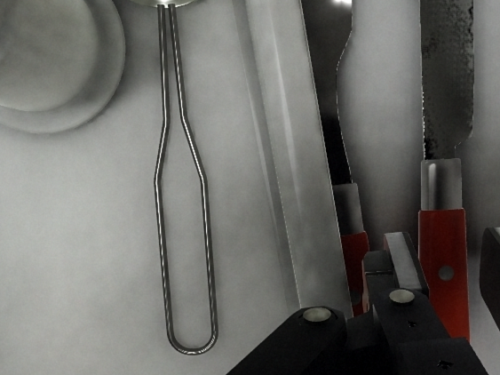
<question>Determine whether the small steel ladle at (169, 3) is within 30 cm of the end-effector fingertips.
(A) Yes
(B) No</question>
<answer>(A)</answer>
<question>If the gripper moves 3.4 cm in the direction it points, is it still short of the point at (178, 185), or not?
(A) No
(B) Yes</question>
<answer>(A)</answer>
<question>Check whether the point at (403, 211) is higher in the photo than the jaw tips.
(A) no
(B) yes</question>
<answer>(B)</answer>
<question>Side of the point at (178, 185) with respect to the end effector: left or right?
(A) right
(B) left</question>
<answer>(B)</answer>
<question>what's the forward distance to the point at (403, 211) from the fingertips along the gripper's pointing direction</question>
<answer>2.2 cm</answer>
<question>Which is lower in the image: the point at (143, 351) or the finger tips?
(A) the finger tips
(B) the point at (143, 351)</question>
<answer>(B)</answer>
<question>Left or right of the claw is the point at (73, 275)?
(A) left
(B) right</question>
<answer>(A)</answer>
